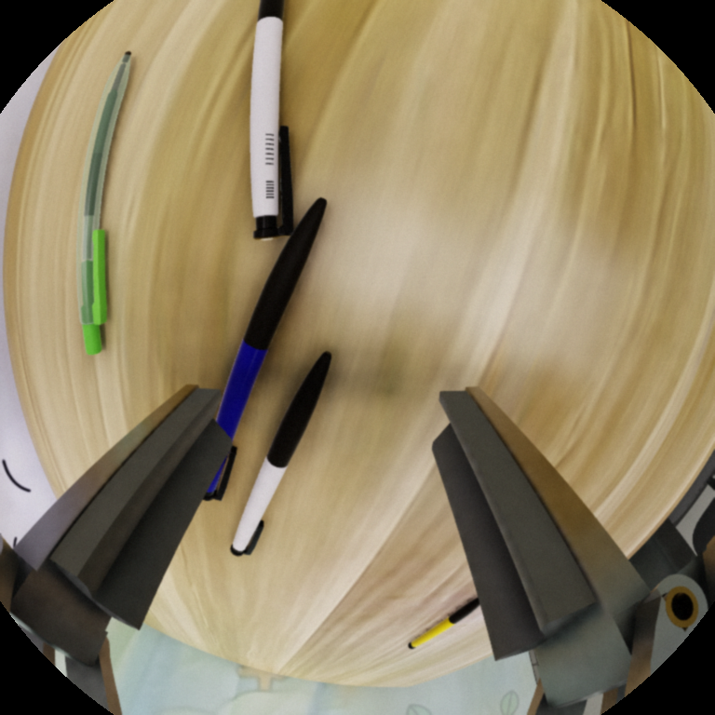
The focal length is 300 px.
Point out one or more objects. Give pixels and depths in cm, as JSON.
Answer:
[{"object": "white pen", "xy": [266, 118], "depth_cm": 6.9}, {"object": "green ballpoint pen", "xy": [95, 272], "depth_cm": 8.8}, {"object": "yellow pen", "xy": [440, 628], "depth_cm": 17.7}, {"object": "blue pen", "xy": [240, 390], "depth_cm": 10.0}]

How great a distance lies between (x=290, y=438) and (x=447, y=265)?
82mm

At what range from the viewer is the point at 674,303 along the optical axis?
0.283 ft

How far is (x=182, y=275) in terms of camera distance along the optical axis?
3.76 inches

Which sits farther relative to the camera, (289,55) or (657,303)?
(657,303)

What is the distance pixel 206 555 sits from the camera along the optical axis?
159 mm

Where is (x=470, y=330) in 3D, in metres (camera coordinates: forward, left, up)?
(0.098, -0.039, 0.010)

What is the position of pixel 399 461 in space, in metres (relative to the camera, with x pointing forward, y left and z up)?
(0.118, -0.018, -0.043)

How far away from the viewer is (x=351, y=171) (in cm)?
8.2

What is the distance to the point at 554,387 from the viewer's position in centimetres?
10.4

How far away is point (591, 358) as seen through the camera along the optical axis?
0.099 meters

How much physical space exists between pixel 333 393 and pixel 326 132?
92 mm

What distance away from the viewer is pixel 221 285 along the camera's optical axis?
0.317 feet

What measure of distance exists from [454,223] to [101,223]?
14.6 cm

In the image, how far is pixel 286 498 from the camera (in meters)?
0.130

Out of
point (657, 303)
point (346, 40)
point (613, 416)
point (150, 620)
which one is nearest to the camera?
point (346, 40)

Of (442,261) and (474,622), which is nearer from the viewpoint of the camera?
(442,261)

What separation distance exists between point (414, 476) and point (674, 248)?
17.1 cm
